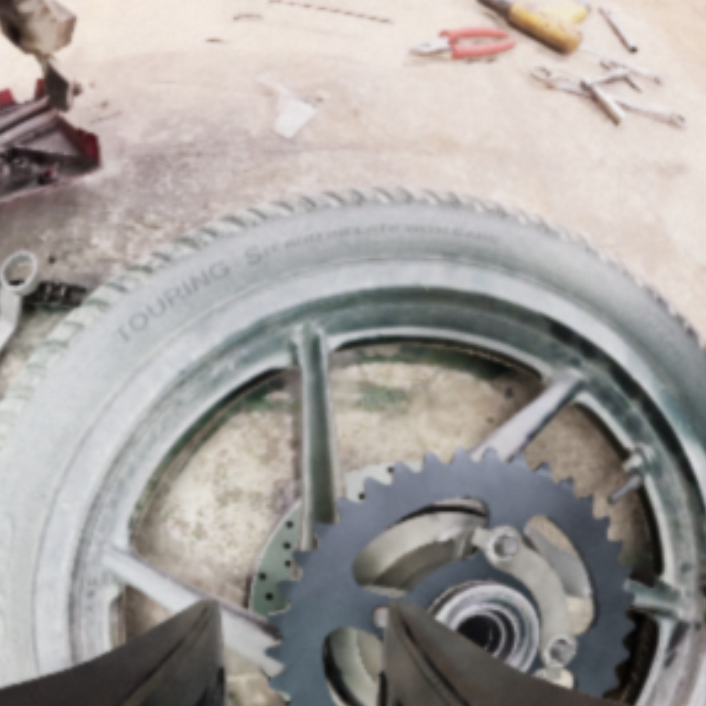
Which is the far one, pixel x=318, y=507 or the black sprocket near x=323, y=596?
pixel x=318, y=507
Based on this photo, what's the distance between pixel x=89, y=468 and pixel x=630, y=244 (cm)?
57.8
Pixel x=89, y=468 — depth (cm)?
26.7
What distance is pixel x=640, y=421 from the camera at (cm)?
34.3
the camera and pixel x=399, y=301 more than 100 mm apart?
Yes
